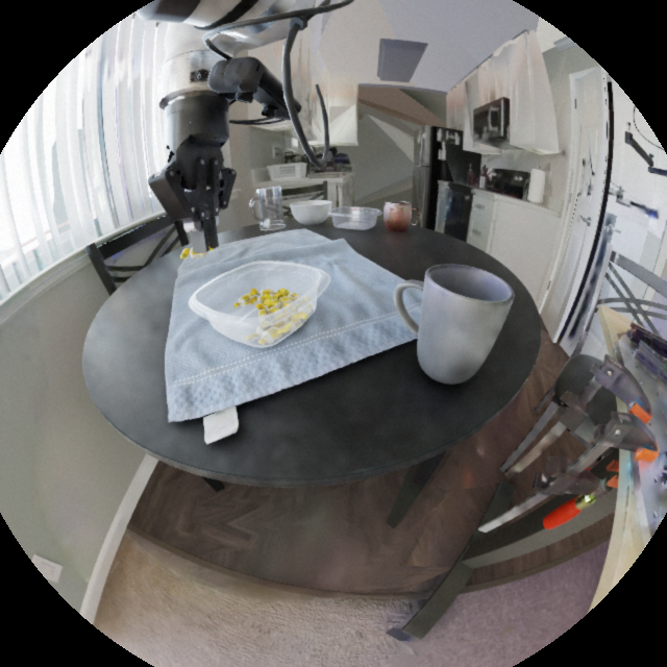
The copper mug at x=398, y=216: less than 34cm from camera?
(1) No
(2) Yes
1

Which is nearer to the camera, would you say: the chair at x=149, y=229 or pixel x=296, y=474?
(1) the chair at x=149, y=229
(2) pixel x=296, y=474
2

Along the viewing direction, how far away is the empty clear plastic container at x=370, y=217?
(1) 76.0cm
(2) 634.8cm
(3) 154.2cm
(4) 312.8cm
1

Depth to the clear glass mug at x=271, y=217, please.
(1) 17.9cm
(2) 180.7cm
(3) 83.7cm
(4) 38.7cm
3

